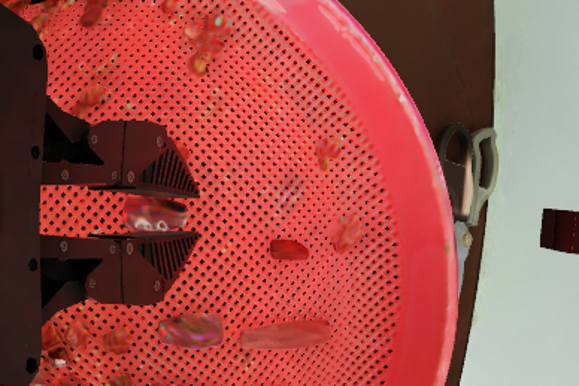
Q: Teleop question: on the wrist feed, do I drive up or down to aim at the red perforated tray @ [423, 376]? Format: JSON
A: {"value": "down"}
Q: Does the red perforated tray lie on the left-hand or right-hand side of the gripper? Format: JSON
A: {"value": "right"}
Q: Going 0.1 m along the direction the fingers point: short of the red perforated tray still? Format: JSON
A: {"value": false}
